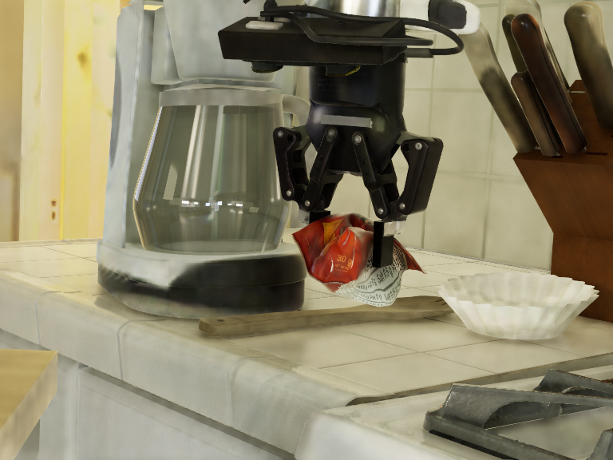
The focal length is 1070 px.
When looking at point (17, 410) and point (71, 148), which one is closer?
point (17, 410)

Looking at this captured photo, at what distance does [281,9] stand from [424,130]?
2.476 ft

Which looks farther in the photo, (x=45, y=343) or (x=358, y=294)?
(x=45, y=343)

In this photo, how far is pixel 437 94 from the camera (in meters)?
1.466

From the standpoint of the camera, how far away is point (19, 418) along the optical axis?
1.873 ft

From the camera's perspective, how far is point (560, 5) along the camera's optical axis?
4.285 ft

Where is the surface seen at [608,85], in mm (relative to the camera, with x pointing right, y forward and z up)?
(264, 937, 126)

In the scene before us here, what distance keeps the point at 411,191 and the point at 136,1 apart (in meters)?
0.384

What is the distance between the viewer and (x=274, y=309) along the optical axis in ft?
3.185

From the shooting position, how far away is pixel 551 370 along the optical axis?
0.735 metres

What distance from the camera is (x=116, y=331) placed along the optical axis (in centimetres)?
91.4

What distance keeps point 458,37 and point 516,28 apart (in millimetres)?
164

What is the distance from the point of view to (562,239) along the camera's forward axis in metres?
1.051

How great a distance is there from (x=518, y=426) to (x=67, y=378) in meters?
0.472

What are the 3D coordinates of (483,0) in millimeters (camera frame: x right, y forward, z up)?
(230, 1398, 299)

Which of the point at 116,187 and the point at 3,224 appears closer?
the point at 116,187

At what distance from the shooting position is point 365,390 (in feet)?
2.403
